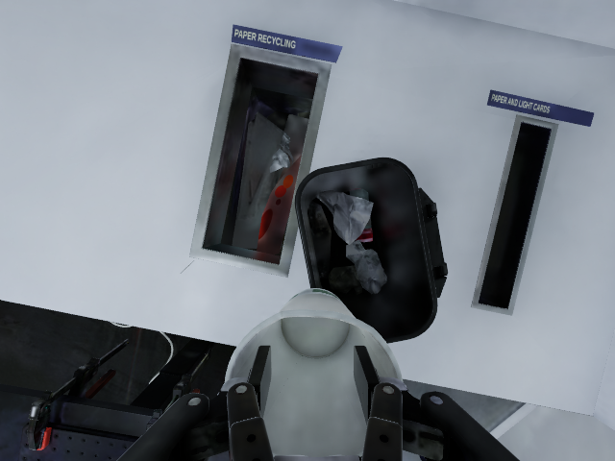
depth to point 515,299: 0.442 m
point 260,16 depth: 0.425 m
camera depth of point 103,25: 0.423 m
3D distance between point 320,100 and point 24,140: 0.480 m
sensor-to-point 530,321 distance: 0.446 m
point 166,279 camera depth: 0.439 m
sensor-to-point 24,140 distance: 0.429 m
